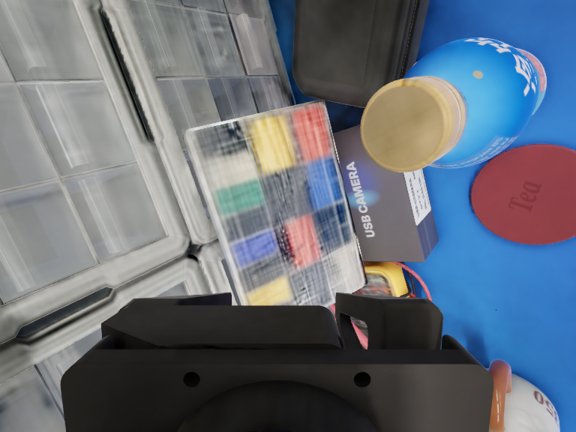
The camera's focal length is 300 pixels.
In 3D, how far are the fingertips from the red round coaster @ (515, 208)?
Around 223 mm, I'd say.
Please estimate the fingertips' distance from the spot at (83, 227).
Approximately 144 mm.
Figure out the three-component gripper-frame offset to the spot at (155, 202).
101 mm left, 53 mm up and 66 mm forward, relative to the hand.
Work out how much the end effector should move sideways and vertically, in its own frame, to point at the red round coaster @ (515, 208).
The alignment correction needed for the red round coaster @ (515, 208) in gripper coordinates is 199 mm right and 46 mm up.
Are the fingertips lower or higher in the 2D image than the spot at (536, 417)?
The fingertips are higher in the 2D image.
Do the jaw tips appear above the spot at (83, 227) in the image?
No.
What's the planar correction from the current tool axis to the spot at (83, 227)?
The alignment correction needed for the spot at (83, 227) in gripper coordinates is 135 mm left and 40 mm up.
